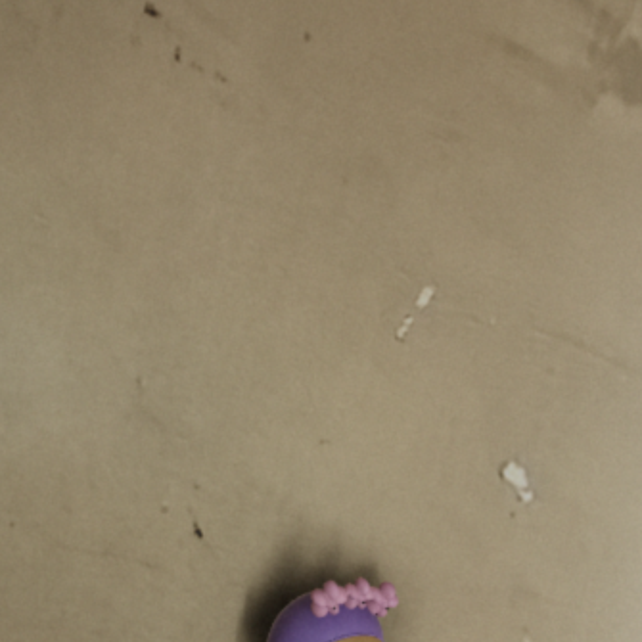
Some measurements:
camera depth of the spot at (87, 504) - 14 inches
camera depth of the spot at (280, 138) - 14 inches
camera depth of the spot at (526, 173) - 13 inches
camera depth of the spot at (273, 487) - 14 inches
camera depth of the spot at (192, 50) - 13 inches
